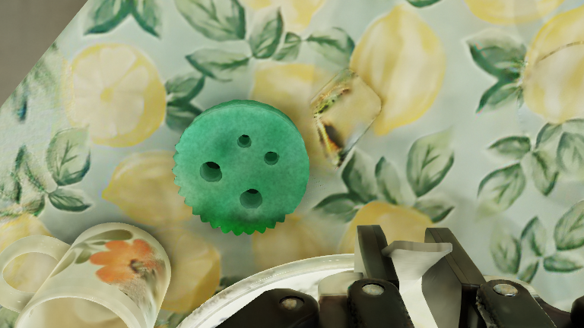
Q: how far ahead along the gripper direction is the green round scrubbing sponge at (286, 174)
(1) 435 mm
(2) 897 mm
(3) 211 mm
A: (3)
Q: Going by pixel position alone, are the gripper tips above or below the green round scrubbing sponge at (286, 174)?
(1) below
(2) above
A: (1)
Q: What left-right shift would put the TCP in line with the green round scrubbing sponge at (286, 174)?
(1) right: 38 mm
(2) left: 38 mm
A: (2)
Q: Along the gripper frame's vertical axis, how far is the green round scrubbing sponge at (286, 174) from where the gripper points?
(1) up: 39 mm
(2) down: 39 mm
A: (2)
